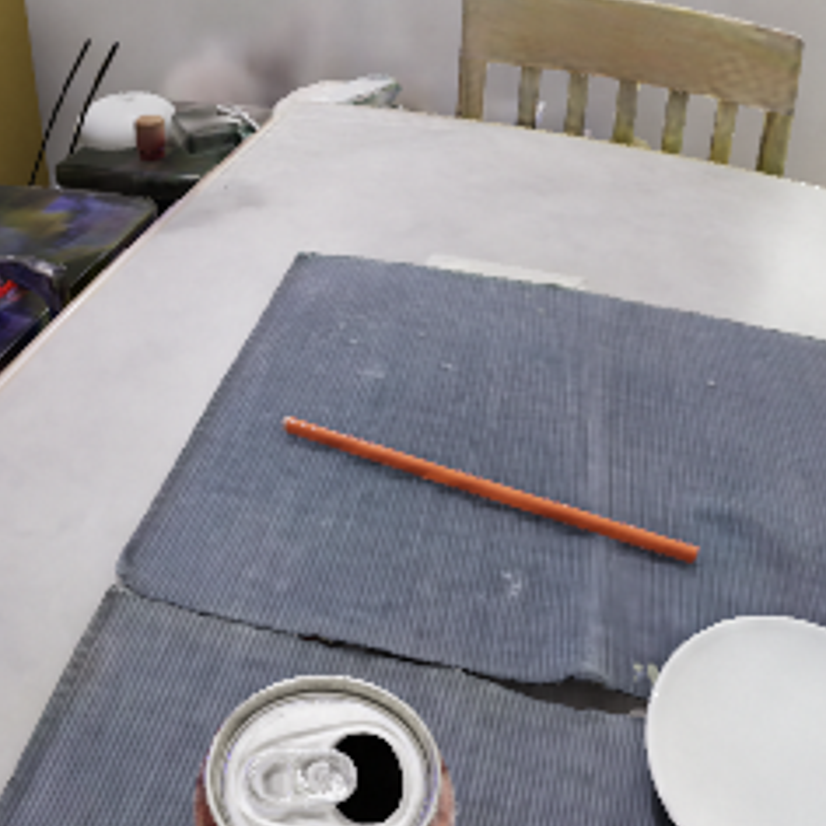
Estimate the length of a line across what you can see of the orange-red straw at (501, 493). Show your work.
Real span: about 22.7 cm
Edge pixels: (284, 424), (695, 556)
Span in the image = sqrt((695 - 284)^2 + (556 - 424)^2) = 432 px
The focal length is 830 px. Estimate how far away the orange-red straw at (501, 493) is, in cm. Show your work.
Distance from the camera = focal length * real span / span in the image = 830 * 22.7 / 432 = 43.6 cm
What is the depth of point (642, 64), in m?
0.874
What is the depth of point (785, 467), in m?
0.433
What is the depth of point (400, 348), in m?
0.520
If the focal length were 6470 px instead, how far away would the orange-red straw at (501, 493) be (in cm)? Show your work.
Distance from the camera = focal length * real span / span in the image = 6470 * 22.7 / 432 = 340.0 cm
